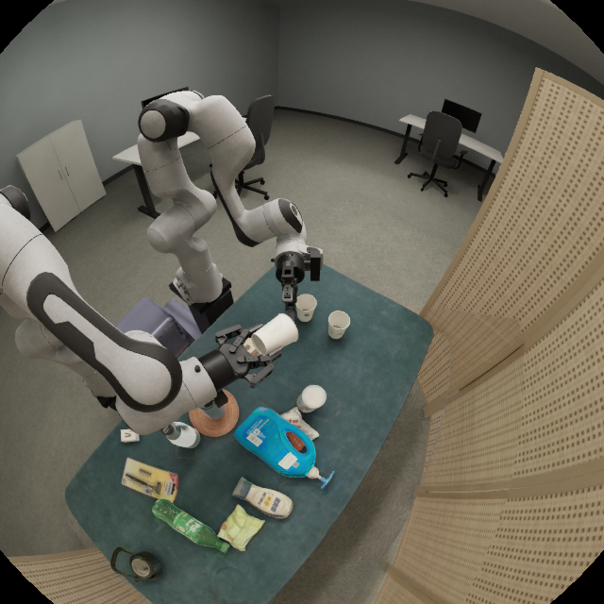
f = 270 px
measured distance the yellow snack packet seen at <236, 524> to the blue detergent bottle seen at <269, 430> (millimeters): 293
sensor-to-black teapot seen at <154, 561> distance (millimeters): 409
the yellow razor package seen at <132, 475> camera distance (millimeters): 576
